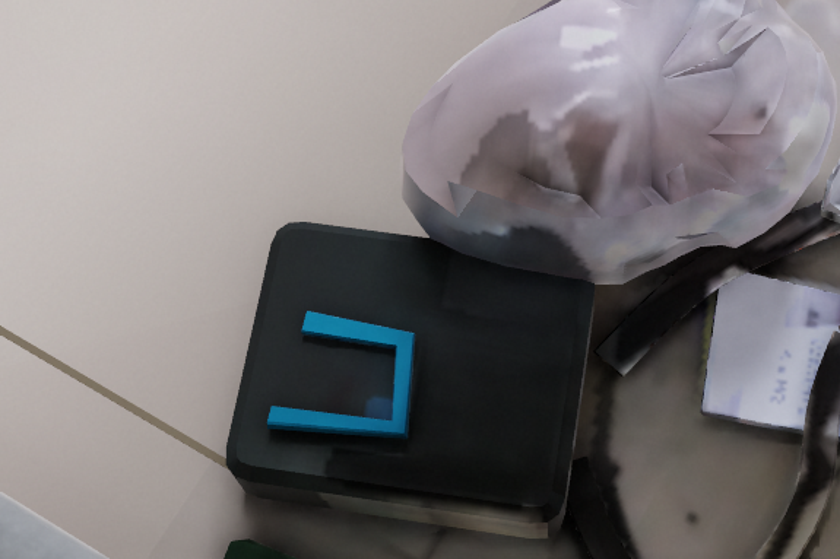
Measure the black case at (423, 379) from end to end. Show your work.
Actual size ≈ 15.5 cm
Edge pixels: (247, 353), (581, 403)
Size in the image = √((581 − 247)² + (403 − 353)²) = 338 px
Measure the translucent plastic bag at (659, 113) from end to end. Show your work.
Actual size ≈ 18.8 cm
Edge pixels: (450, 247), (799, 24)
Size in the image = √((799 − 450)² + (247 − 24)²) = 414 px
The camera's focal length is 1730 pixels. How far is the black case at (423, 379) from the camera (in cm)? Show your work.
Depth = focal length × actual size ÷ size in the image = 1730 × 15.5 ÷ 338 = 79.3 cm
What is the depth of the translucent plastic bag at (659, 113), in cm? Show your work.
Depth = focal length × actual size ÷ size in the image = 1730 × 18.8 ÷ 414 = 78.6 cm
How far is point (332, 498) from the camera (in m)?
0.785
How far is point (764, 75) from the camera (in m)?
0.774
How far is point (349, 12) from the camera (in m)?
0.921
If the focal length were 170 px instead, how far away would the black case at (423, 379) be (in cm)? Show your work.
Depth = focal length × actual size ÷ size in the image = 170 × 15.5 ÷ 338 = 7.8 cm
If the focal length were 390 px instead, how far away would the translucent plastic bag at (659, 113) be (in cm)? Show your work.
Depth = focal length × actual size ÷ size in the image = 390 × 18.8 ÷ 414 = 17.7 cm
